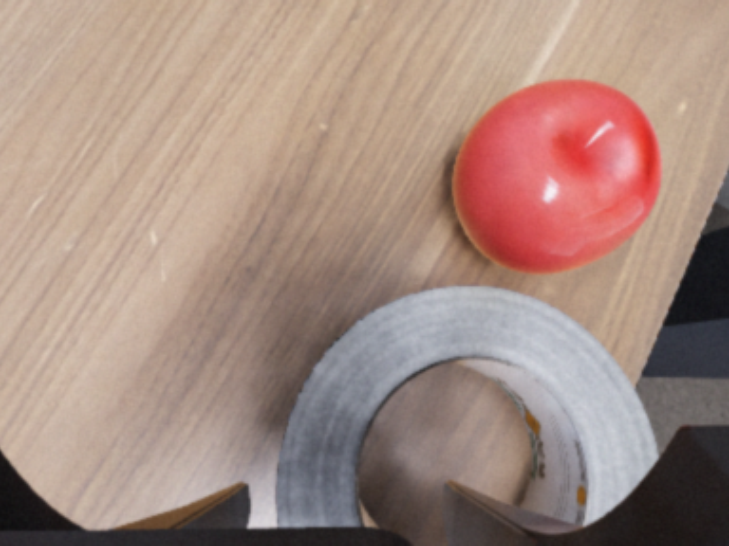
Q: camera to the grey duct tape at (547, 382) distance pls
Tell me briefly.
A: From the lens, the grey duct tape at (547, 382) is about 17.5 cm away.
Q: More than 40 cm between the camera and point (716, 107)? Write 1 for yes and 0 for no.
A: 0
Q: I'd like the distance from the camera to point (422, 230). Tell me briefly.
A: Point (422, 230) lies at roughly 23.5 cm from the camera.
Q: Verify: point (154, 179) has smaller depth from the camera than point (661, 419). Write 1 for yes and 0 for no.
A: 1
